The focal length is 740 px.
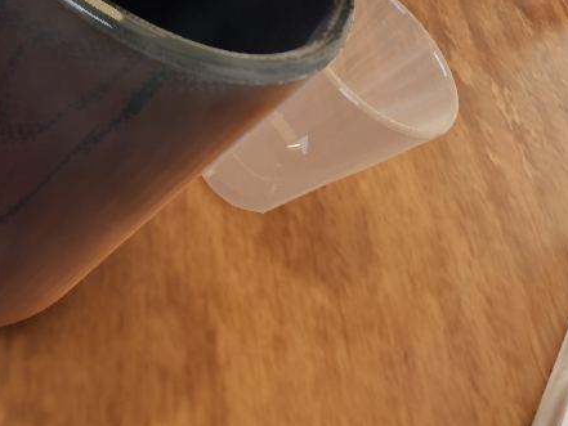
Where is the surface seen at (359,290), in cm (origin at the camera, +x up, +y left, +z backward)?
(-2.3, -2.1, -23.8)

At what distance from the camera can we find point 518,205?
327 millimetres

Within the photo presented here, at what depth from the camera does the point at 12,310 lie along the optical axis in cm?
14.3

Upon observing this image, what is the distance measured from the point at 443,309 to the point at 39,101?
195 mm

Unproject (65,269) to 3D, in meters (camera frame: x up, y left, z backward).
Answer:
(-0.011, 0.040, -0.132)

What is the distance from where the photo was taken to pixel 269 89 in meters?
0.097

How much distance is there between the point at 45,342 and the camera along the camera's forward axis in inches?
6.32

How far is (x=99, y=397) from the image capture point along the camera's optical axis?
0.538 feet

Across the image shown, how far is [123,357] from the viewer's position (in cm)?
17.2

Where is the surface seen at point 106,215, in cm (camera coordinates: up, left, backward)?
(-0.1, 2.8, -11.5)

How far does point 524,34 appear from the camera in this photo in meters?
0.428

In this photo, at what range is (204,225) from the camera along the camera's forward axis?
8.21 inches

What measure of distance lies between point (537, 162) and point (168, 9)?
0.792 feet

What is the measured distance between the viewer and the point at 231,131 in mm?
106
